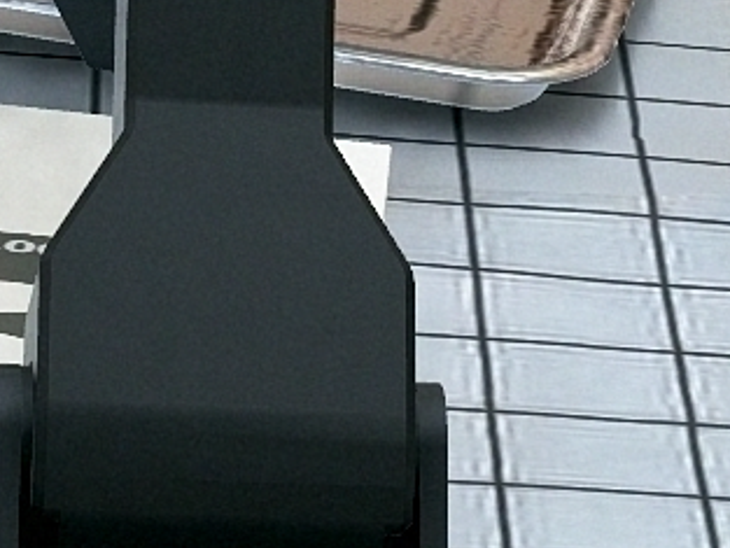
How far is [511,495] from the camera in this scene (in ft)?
4.287

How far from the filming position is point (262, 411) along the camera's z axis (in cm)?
102.6

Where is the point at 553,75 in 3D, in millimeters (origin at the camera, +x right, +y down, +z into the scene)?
(49, -51, 1480)

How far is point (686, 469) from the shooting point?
1.328 m

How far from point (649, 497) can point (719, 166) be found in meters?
0.194

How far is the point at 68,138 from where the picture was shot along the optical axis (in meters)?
1.361

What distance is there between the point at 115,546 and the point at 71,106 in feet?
1.539

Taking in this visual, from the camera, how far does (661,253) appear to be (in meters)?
1.435

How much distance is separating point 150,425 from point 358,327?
0.141 ft

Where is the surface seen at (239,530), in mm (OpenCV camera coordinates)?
(-23, 46, 1025)

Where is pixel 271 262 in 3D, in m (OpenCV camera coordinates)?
(-0.017, -0.002, 1.038)

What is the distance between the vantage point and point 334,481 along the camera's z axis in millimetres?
1025

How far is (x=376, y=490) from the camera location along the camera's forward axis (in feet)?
3.365

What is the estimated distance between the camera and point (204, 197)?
1.042 meters

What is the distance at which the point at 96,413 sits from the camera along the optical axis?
1022mm
